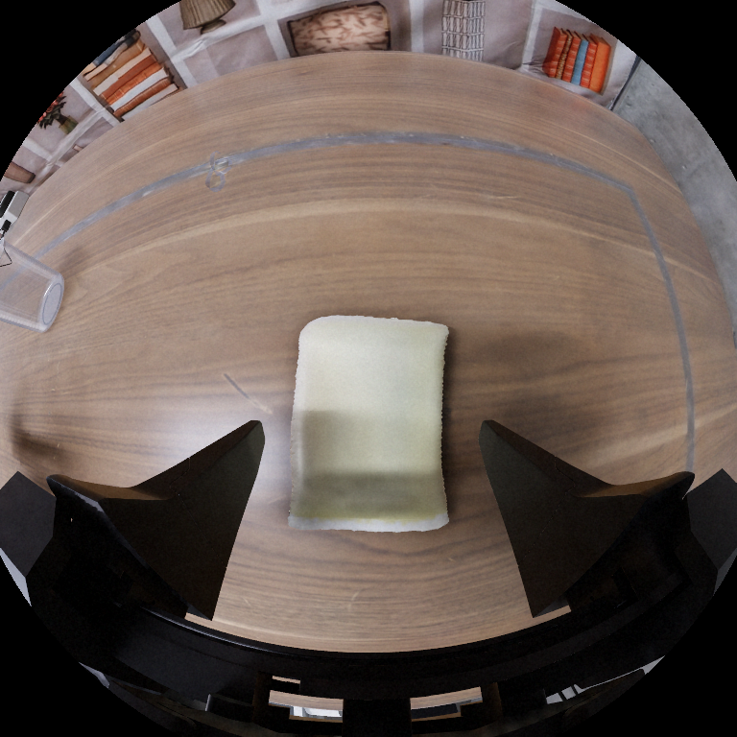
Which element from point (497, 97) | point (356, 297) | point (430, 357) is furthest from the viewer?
point (497, 97)

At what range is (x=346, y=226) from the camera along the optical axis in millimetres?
164

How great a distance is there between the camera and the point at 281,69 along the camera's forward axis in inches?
8.28

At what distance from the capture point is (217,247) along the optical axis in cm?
16.4

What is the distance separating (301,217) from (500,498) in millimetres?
189

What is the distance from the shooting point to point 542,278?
0.521ft

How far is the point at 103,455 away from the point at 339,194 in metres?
0.26

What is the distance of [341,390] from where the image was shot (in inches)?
5.25

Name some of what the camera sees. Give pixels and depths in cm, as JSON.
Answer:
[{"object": "cream sponge", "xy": [351, 429], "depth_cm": 13.1}]

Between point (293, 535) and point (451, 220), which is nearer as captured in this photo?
point (293, 535)

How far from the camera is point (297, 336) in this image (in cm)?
15.4

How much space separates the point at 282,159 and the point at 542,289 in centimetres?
21.5

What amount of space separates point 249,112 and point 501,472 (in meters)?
0.36

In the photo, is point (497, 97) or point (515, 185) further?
point (497, 97)

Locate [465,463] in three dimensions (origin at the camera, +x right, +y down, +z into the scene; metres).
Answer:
(0.053, 0.051, 0.143)

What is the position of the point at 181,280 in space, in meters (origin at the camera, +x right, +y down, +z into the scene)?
(-0.129, -0.061, 0.161)

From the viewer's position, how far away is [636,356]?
150mm

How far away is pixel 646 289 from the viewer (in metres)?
0.16
